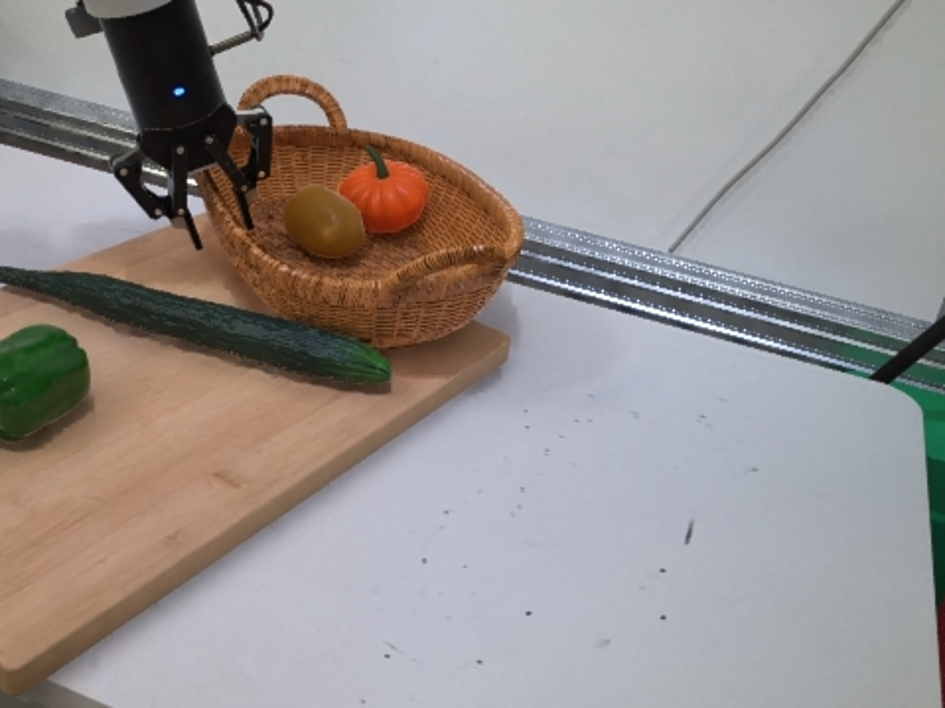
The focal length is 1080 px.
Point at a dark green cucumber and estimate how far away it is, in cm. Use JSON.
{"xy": [158, 308], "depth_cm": 85.9}
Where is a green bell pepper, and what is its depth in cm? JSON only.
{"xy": [14, 403], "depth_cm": 71.2}
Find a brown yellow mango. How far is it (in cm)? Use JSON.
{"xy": [308, 215], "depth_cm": 99.2}
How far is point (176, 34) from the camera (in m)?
0.81
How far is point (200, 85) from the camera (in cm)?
84.0
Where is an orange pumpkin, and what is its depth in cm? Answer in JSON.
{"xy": [381, 210], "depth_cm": 102.9}
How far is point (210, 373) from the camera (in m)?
0.84
